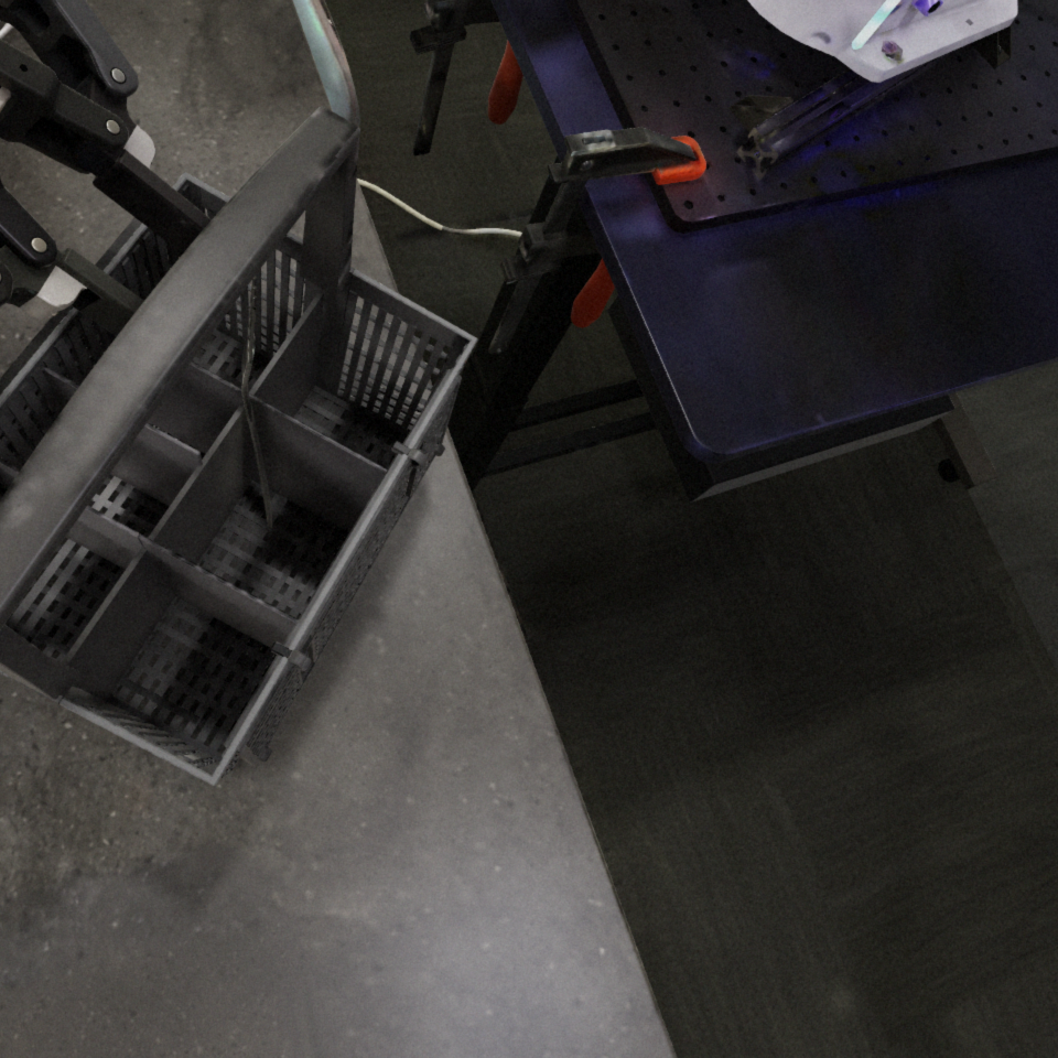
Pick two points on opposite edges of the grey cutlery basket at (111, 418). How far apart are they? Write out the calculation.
Physical size ≈ 21.9 cm
Opposite edges: (40, 694), (359, 135)
Size in pixels = √((359 - 40)² + (694 - 135)²) = 644 px
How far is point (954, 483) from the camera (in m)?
1.775
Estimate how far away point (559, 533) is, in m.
1.548
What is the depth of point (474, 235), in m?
1.690
